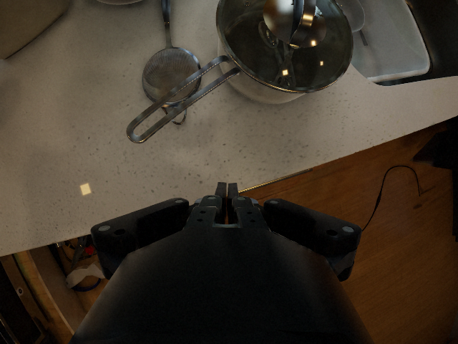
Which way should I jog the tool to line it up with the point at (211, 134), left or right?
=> Left, I think.
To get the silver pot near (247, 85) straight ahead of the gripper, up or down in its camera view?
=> Go up to aim at the silver pot near (247, 85).
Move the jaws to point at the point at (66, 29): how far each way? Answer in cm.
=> Translate 29.0 centimetres left and 23.9 centimetres up.
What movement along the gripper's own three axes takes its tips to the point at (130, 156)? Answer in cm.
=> Roughly 14.7 centimetres left, 0.5 centimetres up and 15.8 centimetres forward.
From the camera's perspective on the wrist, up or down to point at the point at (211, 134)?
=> Looks like up.
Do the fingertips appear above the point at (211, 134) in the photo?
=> No.
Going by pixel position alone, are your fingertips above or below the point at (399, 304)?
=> The fingertips appear above the point at (399, 304) in the 2D image.
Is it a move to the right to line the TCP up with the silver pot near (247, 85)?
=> Yes.
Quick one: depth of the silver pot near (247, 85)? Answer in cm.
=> Approximately 28.4 centimetres.
